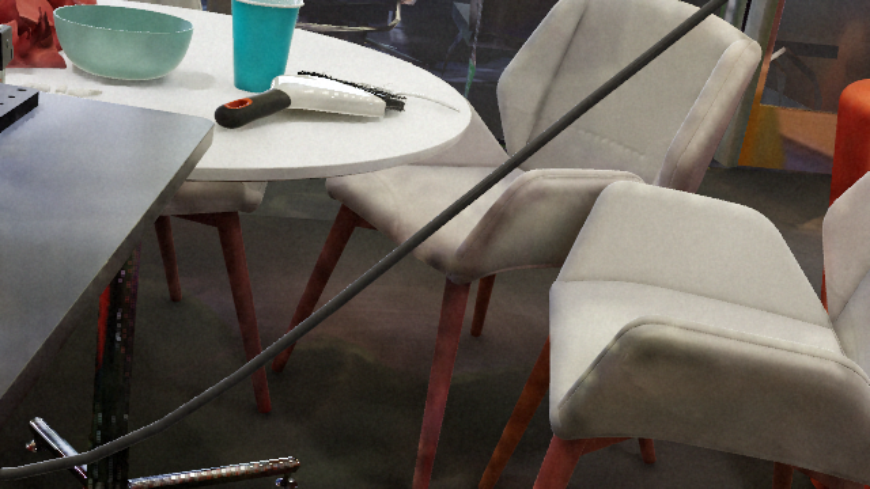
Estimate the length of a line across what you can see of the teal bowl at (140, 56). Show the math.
Physical span ≈ 15.5 cm
Edges: (57, 36), (187, 49)
Span in the image = √((187 − 57)² + (49 − 36)²) = 131 px
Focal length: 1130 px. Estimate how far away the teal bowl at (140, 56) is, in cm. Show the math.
Distance = focal length × physical span / span in the image = 1130 × 15.5 / 131 = 133.7 cm
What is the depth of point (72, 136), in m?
0.89
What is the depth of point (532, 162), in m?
2.38
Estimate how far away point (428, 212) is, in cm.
201.6
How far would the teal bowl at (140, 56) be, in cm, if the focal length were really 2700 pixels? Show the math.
Distance = focal length × physical span / span in the image = 2700 × 15.5 / 131 = 319.5 cm
